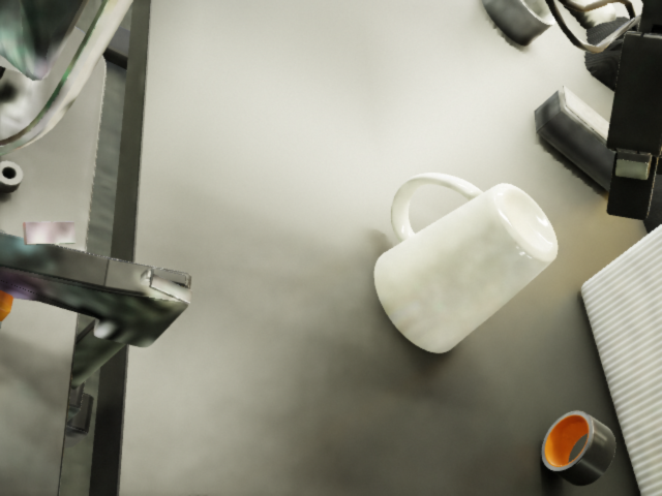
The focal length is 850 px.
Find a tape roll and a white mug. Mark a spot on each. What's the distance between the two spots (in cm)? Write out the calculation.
Tape roll: pixel (557, 441), depth ≈ 60.1 cm
White mug: pixel (483, 244), depth ≈ 52.8 cm
Difference in the image plane ≈ 15.4 cm
Depth difference = 60.1 - 52.8 = 7.3 cm
Straight-line distance = √(difference in the image plane² + depth difference²) = √(15.4² + 7.3²) = 17.0 cm
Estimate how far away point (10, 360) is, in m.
0.329
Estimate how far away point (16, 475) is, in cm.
30.6
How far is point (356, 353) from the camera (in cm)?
52.9
